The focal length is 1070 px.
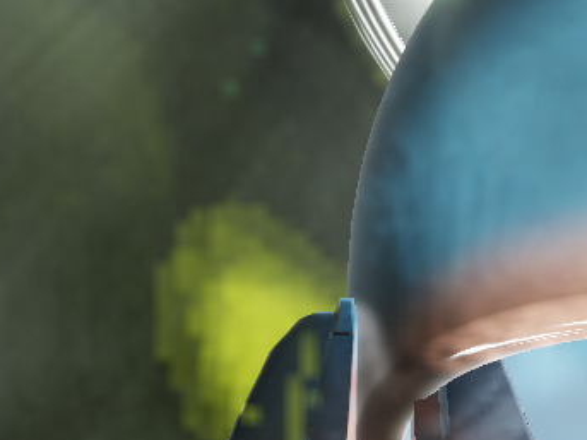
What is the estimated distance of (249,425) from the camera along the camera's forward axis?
0.244 ft

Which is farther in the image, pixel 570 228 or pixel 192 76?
pixel 192 76

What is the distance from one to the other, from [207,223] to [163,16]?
3.7 centimetres

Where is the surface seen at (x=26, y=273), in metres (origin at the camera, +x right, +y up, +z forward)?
(-0.037, -0.008, 0.156)

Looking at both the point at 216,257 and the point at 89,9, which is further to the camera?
the point at 216,257

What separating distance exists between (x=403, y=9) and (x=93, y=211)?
0.08 m

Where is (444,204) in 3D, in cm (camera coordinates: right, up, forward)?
(1.0, 0.1, 7.1)

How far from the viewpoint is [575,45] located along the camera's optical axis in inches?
2.56

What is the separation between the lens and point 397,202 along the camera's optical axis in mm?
77

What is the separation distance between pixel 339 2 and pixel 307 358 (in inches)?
5.84

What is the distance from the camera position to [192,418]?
0.18 m

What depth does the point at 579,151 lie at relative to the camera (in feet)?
0.20

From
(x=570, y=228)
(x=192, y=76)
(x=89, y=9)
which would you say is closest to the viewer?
(x=570, y=228)

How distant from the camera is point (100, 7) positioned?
0.16m

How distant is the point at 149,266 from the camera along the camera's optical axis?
0.586 ft

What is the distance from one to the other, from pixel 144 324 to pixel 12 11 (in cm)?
6.0

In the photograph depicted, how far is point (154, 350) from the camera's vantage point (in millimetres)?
180

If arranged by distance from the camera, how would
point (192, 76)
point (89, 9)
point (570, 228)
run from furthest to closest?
point (192, 76), point (89, 9), point (570, 228)

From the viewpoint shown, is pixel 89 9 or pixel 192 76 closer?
pixel 89 9

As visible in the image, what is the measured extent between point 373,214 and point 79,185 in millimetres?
89

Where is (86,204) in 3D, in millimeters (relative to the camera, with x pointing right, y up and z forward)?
(-30, 2, 165)

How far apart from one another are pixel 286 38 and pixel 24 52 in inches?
2.84

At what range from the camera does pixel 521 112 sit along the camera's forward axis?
67mm
